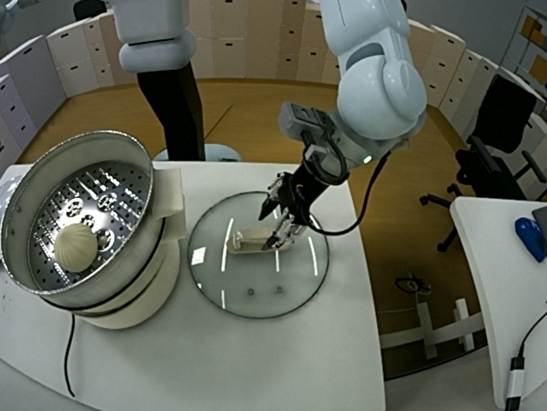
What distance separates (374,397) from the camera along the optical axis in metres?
0.330

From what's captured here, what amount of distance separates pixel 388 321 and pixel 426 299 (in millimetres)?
279

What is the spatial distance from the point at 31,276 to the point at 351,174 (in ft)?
5.624

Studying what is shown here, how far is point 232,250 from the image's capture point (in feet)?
1.503

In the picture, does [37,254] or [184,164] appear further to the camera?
[184,164]

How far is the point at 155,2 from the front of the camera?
462mm

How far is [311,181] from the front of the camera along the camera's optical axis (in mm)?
317

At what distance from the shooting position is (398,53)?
0.200 m

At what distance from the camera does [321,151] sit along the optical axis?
0.228 metres

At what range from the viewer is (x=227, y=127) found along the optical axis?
186.7 centimetres

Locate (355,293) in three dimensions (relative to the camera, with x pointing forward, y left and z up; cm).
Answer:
(45.0, -15.8, -17.1)

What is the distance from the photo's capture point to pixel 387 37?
7.95 inches

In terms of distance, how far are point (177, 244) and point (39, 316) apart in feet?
1.234

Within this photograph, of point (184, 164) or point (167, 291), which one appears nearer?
point (167, 291)

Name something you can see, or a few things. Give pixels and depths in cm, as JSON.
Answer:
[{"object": "office chair", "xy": [506, 126], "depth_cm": 101.1}, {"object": "steamed baozi", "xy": [77, 250], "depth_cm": 27.3}, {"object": "mouse", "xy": [523, 227], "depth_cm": 28.3}, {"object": "cream electric cooker", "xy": [178, 229], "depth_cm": 36.1}]

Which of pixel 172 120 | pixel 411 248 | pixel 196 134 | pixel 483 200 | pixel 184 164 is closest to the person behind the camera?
pixel 483 200

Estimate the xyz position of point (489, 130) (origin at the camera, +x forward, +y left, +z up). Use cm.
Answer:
(103.1, -125.4, 41.0)

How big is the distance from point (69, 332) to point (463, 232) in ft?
2.354
